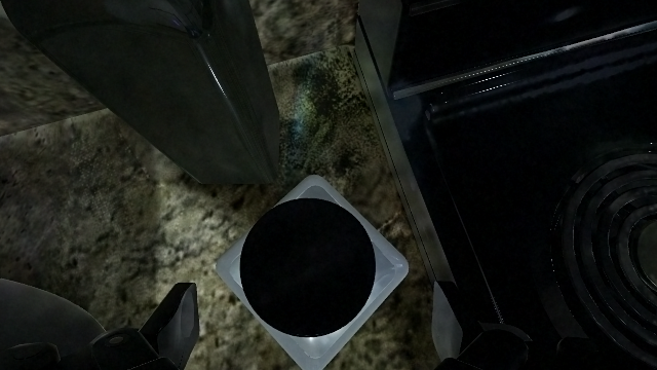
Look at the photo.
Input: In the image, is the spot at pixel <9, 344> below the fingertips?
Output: yes
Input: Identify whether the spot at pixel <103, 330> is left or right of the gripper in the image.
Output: left
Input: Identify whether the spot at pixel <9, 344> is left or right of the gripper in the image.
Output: left
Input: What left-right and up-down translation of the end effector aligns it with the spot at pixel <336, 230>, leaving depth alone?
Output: right: 0.8 centimetres and up: 2.4 centimetres
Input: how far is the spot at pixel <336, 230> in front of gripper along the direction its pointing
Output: 0.6 centimetres
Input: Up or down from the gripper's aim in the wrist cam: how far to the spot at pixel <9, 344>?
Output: down: 4.1 centimetres
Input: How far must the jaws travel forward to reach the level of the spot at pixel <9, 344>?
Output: 3.0 centimetres
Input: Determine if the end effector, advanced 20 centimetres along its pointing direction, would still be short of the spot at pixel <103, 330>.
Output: no
